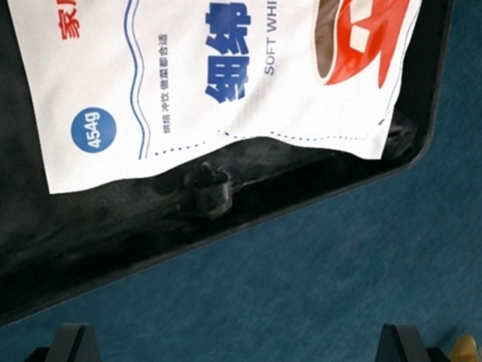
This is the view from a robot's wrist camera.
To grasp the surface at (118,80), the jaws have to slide left.
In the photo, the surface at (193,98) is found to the left of the gripper.
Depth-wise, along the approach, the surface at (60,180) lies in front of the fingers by 10.7 centimeters.
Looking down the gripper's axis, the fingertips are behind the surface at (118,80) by 11.1 centimeters.
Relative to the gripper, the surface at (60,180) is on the left.
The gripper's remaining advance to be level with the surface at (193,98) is 11.8 centimeters.
